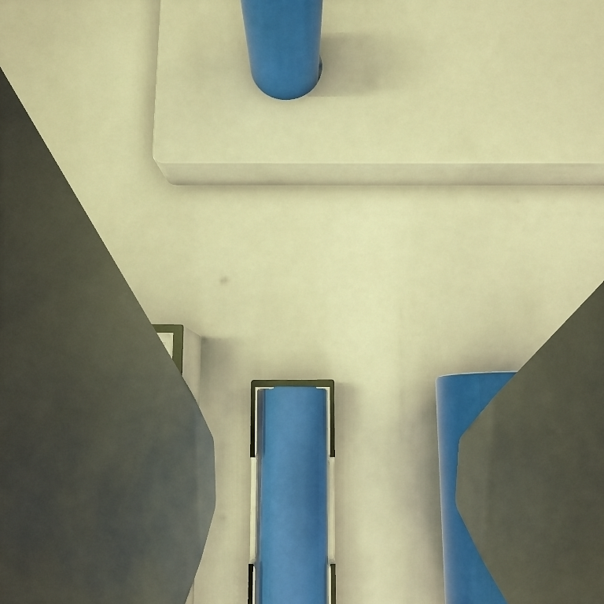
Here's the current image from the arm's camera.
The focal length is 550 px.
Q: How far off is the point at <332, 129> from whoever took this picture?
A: Approximately 13.0 centimeters.
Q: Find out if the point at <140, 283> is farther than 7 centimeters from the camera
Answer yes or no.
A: Yes.
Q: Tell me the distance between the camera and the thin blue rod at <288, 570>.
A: Approximately 11.2 centimeters.
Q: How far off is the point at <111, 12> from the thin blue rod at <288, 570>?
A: Approximately 14.7 centimeters.
